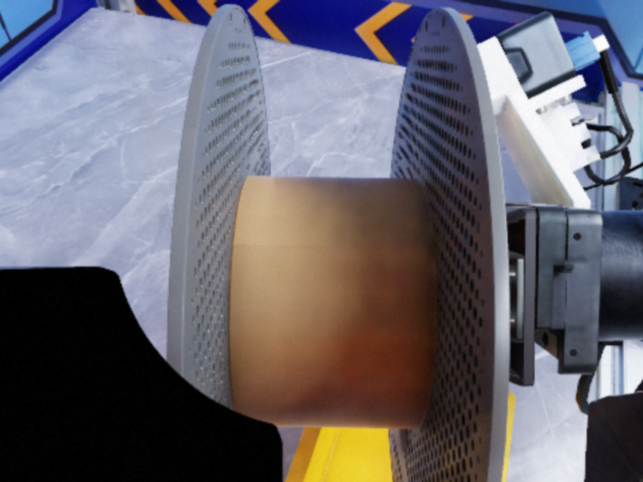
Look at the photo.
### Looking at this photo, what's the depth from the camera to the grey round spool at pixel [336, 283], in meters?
It's 0.169 meters away.

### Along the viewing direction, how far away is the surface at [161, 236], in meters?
About 0.560 meters.

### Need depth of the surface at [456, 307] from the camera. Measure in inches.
I'd estimate 5.7 inches.

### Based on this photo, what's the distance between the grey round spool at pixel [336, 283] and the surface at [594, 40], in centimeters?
~17.8 centimeters

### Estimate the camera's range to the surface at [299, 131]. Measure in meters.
Roughly 0.669 meters.

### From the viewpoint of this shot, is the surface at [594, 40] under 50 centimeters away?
yes

